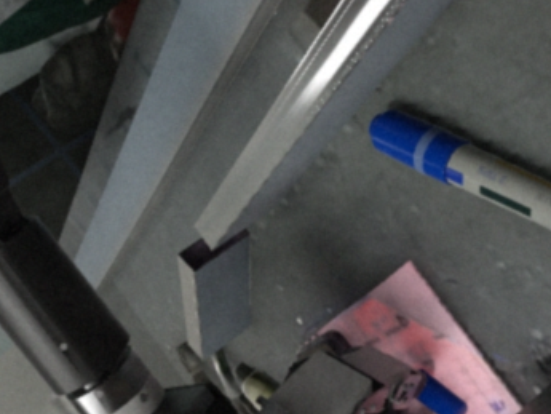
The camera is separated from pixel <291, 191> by 0.560 m.
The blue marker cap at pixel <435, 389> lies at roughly 0.529 m from the camera.
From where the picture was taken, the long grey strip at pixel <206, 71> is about 0.517 m away.
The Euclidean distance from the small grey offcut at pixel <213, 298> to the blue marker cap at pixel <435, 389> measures 0.194 m.
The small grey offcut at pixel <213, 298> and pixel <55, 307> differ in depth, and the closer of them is pixel <55, 307>.
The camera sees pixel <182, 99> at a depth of 0.562 m.
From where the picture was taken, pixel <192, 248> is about 0.637 m away.
